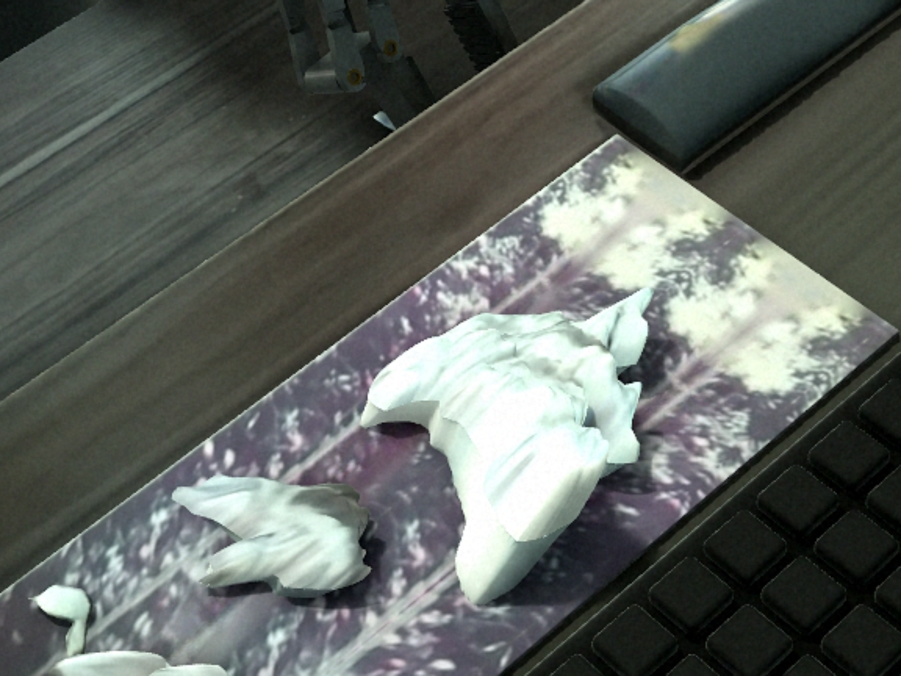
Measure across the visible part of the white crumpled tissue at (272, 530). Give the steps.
Physical size ≈ 3.0 cm
Edge pixels: (268, 583), (276, 480)
Size in pixels = √((276 − 268)² + (583 − 480)²) = 103 px
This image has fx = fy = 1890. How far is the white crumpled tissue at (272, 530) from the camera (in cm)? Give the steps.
Depth = focal length × physical size ÷ size in pixels = 1890 × 3.0 ÷ 103 = 55.0 cm
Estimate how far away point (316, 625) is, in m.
0.524
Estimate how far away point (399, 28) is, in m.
0.841
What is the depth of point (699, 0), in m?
0.676
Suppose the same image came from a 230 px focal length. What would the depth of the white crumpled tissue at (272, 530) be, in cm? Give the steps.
Depth = focal length × physical size ÷ size in pixels = 230 × 3.0 ÷ 103 = 6.7 cm
